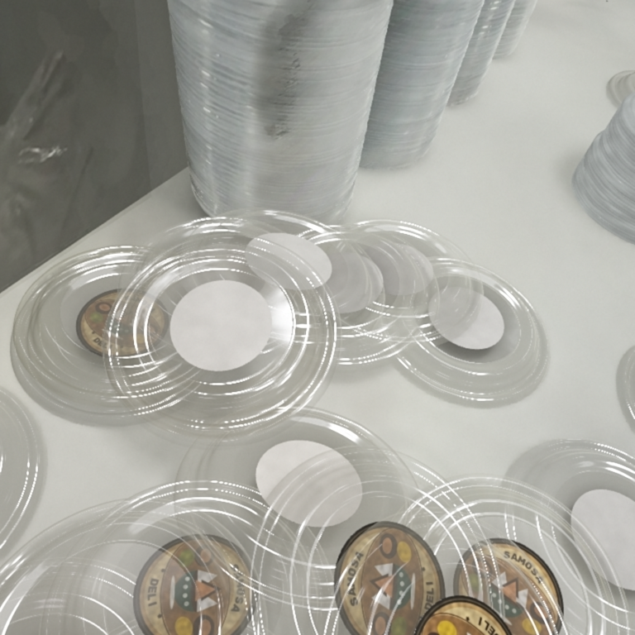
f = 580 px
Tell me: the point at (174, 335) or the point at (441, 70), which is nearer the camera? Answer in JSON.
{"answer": "point at (174, 335)"}
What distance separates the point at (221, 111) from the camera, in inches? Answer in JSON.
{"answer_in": 15.9}
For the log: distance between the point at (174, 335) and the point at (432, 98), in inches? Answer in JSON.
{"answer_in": 13.8}
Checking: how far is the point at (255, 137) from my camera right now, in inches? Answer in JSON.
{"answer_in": 16.2}
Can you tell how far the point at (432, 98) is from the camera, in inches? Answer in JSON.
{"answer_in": 21.7}
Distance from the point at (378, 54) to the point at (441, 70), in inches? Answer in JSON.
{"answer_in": 5.7}
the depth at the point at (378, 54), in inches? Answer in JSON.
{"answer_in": 15.9}
